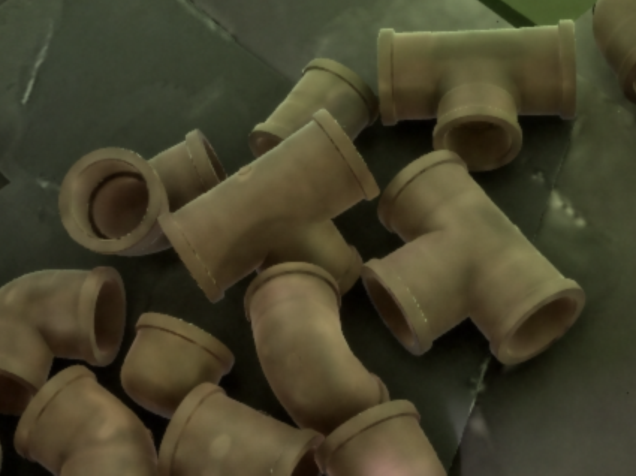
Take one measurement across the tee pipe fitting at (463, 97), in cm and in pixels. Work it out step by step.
Real size ≈ 6.9 cm
Edge pixels: (378, 102), (576, 92)
Apparent size = √((576 - 378)² + (102 - 92)²) = 198 px
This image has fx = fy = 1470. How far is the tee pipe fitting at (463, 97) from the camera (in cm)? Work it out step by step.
Depth = focal length · real size / apparent size = 1470 · 6.9 / 198 = 51.2 cm
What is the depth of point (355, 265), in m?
0.50
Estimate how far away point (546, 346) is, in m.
0.49
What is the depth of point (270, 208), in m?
0.48
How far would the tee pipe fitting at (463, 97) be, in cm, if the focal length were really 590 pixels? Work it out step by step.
Depth = focal length · real size / apparent size = 590 · 6.9 / 198 = 20.6 cm
